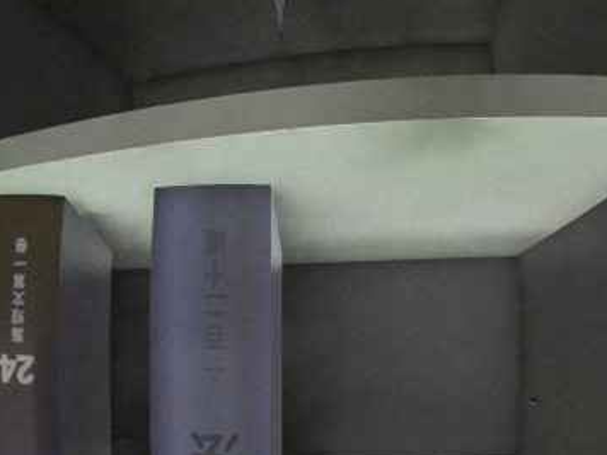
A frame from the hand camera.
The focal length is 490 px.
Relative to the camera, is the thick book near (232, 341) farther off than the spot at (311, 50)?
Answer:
No.
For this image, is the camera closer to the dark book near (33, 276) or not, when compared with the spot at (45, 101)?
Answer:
Yes.
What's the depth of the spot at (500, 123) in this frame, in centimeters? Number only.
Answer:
12.5
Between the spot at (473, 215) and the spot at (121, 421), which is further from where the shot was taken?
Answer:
spot at (121, 421)
